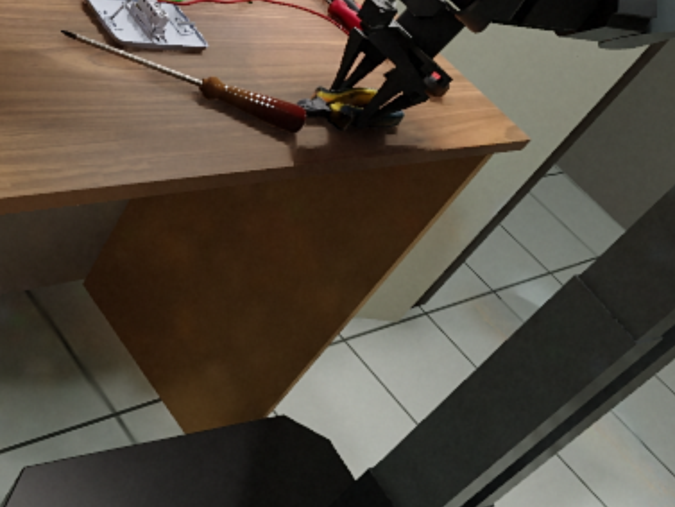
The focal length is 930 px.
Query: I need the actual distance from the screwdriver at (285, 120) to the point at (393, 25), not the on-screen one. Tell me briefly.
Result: Around 14.0 centimetres.
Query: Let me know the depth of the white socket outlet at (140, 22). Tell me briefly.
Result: Estimated at 93.7 centimetres.
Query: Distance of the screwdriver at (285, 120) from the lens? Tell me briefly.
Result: 93.1 centimetres.
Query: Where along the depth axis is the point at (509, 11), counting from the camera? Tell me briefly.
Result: About 103.8 centimetres from the camera.
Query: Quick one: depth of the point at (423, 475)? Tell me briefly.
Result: Close to 96.0 centimetres.
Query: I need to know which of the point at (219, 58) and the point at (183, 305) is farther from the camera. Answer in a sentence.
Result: It would be the point at (183, 305).
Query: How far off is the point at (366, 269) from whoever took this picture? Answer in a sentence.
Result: It's 143.3 centimetres away.
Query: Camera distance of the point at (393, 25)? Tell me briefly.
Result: 95.3 centimetres or so.
